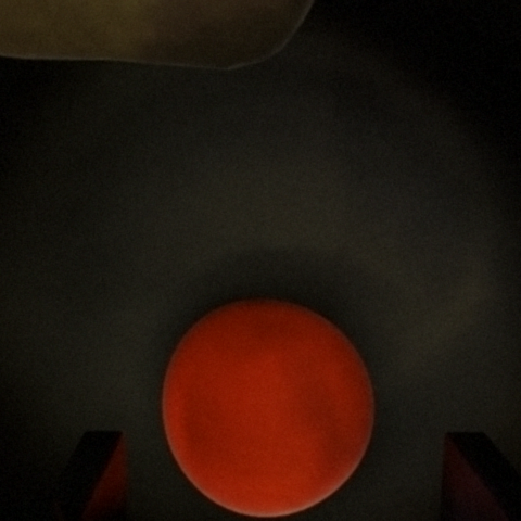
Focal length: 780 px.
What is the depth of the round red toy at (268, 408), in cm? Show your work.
Physical size ≈ 4.3 cm
Edge pixels: (268, 299), (268, 516)
Size in the image = 516 - 299 = 217 px
Depth = focal length · physical size / size in the image = 780 · 4.3 / 217 = 15.5 cm
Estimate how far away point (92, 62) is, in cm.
14.3
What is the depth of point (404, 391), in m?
0.184
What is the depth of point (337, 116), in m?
0.155
